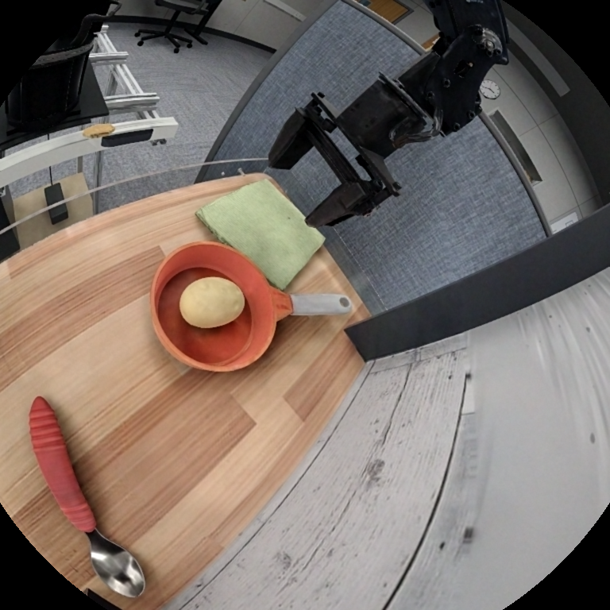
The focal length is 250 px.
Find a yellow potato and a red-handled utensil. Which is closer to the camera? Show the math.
Yellow potato: at (210, 310), depth ≈ 13.8 cm
Red-handled utensil: at (54, 438), depth ≈ 6.8 cm
Comparison: 6.8 < 13.8
Answer: red-handled utensil
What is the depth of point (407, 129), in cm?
12.4
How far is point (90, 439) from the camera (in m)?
0.090
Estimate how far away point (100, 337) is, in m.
0.116
